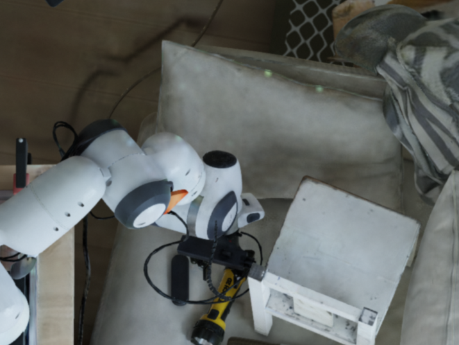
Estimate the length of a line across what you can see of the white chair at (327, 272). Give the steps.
Physical size ≈ 30.0 cm
Edges: (306, 328), (358, 195)
Apparent size = sqrt((358 - 306)^2 + (328 - 195)^2) = 143 px
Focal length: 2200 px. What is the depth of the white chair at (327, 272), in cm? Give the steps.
Depth = focal length * physical size / apparent size = 2200 * 30.0 / 143 = 461.5 cm
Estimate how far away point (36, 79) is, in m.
5.30
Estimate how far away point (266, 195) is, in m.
4.77
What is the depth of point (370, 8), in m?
4.78
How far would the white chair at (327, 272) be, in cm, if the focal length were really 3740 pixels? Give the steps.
Depth = focal length * physical size / apparent size = 3740 * 30.0 / 143 = 784.6 cm
